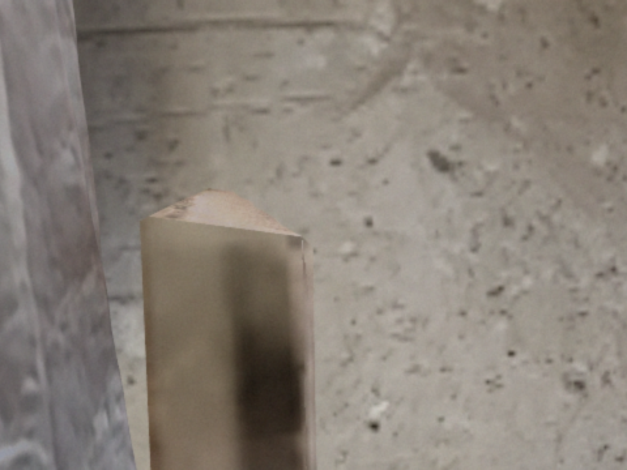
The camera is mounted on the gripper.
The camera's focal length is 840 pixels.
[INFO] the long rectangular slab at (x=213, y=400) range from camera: 5.5 centimetres
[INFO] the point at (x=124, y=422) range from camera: 26.8 centimetres
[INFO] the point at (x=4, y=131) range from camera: 18.5 centimetres
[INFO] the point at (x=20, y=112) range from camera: 19.2 centimetres
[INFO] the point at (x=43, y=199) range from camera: 20.5 centimetres
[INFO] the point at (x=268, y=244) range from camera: 5.6 centimetres
